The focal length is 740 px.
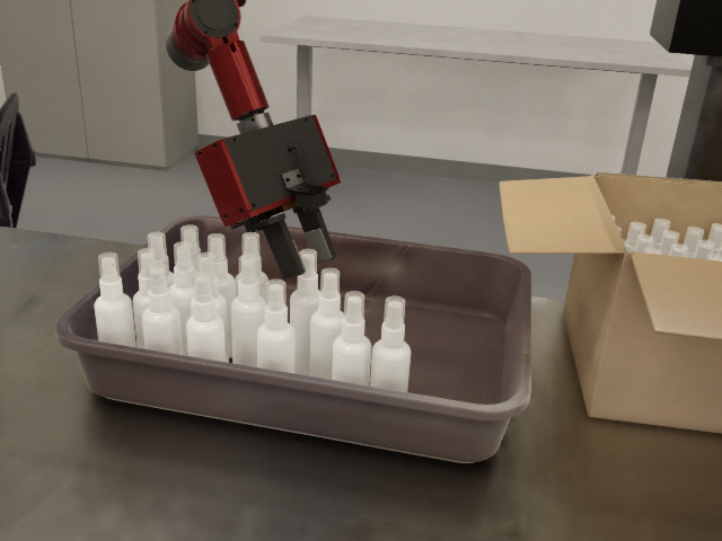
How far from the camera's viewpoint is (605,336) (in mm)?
790

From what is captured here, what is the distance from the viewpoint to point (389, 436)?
2.444 feet

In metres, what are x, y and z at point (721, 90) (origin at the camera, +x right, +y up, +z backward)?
(0.504, 0.252, -1.041)

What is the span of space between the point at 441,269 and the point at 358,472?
1.213 ft

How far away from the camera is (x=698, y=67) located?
43.90 inches

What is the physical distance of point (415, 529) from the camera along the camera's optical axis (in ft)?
2.199

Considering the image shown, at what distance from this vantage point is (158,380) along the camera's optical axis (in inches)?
30.53

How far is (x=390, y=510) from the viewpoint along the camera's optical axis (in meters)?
0.690

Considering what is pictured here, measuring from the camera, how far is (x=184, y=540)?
25.43 inches

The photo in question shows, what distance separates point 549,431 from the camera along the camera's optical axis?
2.652 feet

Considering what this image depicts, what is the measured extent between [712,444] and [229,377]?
51.8cm

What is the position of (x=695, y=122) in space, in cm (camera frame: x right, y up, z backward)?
(49.1, 21.8, -109.3)

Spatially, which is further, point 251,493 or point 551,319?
point 551,319

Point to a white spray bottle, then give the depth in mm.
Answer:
(273, 346), 757 mm

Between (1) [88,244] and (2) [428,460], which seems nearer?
(2) [428,460]

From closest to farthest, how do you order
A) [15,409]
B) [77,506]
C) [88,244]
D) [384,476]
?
1. [77,506]
2. [384,476]
3. [15,409]
4. [88,244]

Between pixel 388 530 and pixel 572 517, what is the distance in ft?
0.570

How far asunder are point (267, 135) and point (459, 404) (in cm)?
33.9
